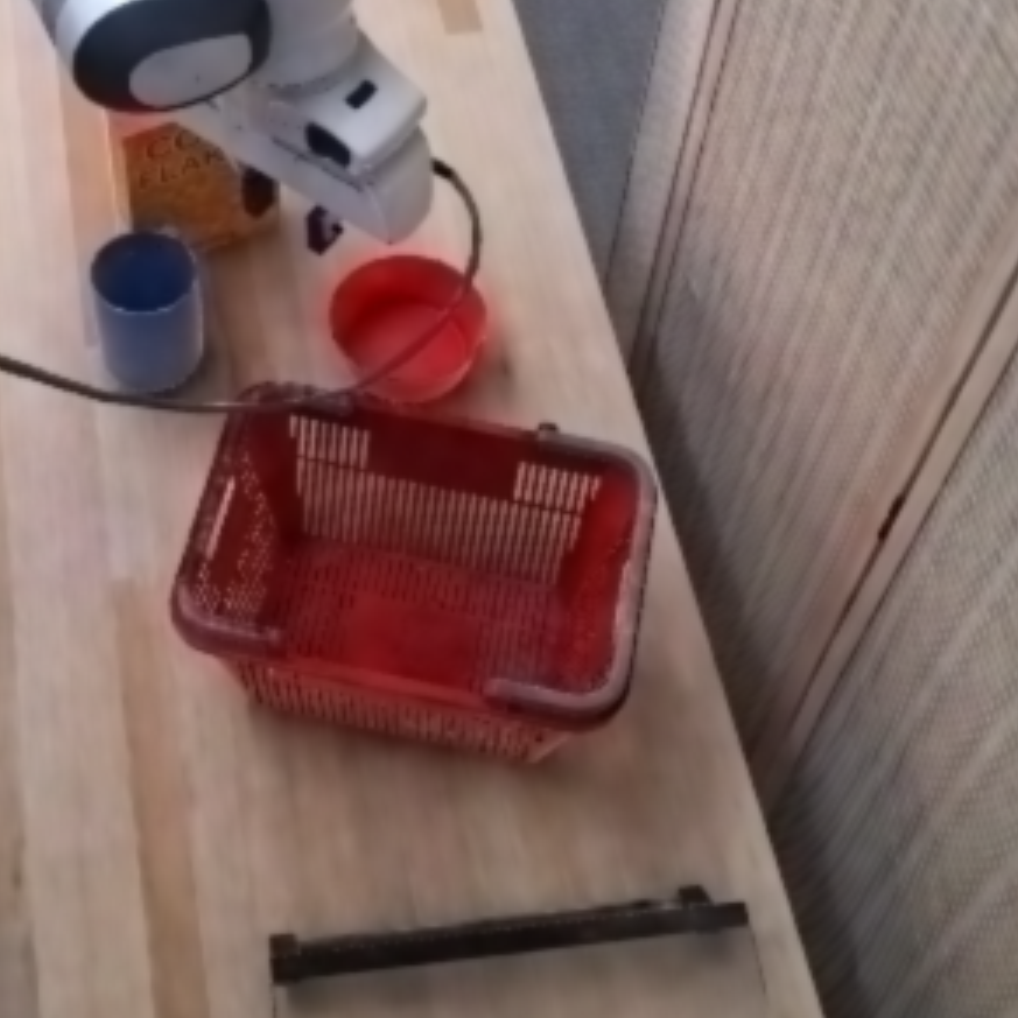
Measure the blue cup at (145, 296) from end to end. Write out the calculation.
Actual size: about 11.9 cm
Edges: (139, 231), (155, 391)
Apparent size = sqrt((155 - 139)^2 + (391 - 231)^2) = 161 px
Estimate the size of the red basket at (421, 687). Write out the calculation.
Actual size: about 28.1 cm
Edges: (192, 518), (639, 615)
Apparent size = sqrt((639 - 192)^2 + (615 - 518)^2) = 457 px
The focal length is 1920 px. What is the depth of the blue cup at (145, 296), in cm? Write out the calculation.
Distance = focal length * actual size / apparent size = 1920 * 11.9 / 161 = 141.9 cm
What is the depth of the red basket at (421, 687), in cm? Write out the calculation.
Distance = focal length * actual size / apparent size = 1920 * 28.1 / 457 = 118.1 cm
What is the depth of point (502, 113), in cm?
162.0
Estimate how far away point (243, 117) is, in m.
1.14
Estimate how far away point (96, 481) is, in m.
1.39
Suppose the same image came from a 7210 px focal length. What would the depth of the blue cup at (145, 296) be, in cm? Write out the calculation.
Distance = focal length * actual size / apparent size = 7210 * 11.9 / 161 = 532.9 cm
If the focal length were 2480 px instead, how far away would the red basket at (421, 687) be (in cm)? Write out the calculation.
Distance = focal length * actual size / apparent size = 2480 * 28.1 / 457 = 152.5 cm
